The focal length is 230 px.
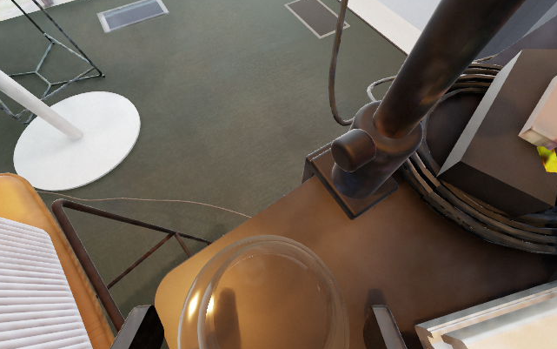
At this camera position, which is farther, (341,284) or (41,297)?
(41,297)

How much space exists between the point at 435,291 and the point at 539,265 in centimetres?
7.3

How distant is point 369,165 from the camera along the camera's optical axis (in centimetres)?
11.9

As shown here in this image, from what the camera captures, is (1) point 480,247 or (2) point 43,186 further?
(2) point 43,186

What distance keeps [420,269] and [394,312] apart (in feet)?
0.106

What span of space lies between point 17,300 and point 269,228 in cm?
18.9

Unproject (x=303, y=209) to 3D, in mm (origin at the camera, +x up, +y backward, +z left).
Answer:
(-25, -169, -19)

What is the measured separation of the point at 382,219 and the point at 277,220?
75 millimetres

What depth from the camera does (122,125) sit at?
1194 millimetres

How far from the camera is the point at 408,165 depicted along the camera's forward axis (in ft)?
0.534

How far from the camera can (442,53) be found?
70mm

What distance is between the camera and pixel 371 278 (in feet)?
0.486

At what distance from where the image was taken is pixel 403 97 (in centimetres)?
8.9

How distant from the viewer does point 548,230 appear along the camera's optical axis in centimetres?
14.1

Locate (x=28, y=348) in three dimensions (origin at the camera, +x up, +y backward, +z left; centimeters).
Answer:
(-11.3, -15.5, 16.3)

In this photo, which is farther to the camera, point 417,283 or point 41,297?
point 41,297

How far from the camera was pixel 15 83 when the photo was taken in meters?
0.874
